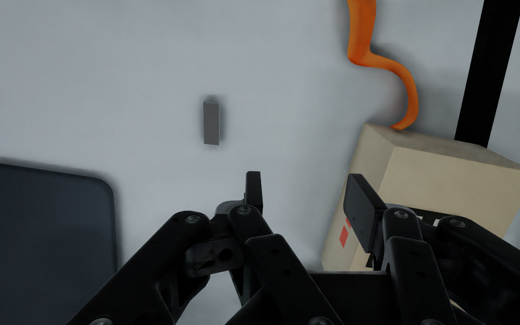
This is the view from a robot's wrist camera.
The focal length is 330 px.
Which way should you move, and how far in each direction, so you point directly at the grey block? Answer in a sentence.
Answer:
You point straight at the grey block after moving 2.2 in to the left and 0.1 in up.
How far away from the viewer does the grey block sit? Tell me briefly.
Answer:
The scene depth at the grey block is 10.1 in.
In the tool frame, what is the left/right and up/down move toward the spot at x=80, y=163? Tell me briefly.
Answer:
You'd move 6.5 in to the left and 1.1 in down.
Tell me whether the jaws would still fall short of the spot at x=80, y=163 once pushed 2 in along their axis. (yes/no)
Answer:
yes
